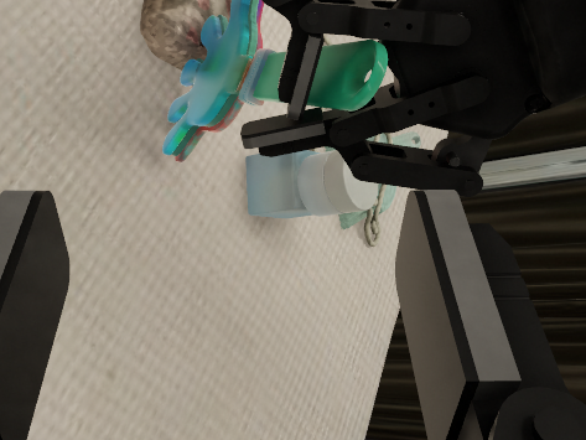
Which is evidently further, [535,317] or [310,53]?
[310,53]

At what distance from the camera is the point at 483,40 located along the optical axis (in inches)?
11.54

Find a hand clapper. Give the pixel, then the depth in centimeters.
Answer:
[214,78], 43.9 centimeters

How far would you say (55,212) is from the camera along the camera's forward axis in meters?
0.113

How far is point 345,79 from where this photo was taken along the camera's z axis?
30.0cm

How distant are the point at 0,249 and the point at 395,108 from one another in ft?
0.736

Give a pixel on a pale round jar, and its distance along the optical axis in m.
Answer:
[311, 198], 0.548 m

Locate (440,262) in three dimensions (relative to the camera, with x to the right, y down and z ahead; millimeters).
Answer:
(20, 6, 99)

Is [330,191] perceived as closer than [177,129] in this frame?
No

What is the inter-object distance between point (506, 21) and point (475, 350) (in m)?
0.232

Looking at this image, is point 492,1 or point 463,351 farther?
point 492,1

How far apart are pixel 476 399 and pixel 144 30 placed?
463mm

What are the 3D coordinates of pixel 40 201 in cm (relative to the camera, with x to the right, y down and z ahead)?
(-3.8, -0.3, 10.5)

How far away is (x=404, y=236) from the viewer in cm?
11.7

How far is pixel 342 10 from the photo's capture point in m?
0.287

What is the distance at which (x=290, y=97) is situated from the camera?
30.7 centimetres

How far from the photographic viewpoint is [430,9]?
0.288 meters

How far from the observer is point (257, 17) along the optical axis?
1.477 feet

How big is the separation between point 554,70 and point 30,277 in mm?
232

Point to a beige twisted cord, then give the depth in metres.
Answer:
(374,223), 0.710 metres
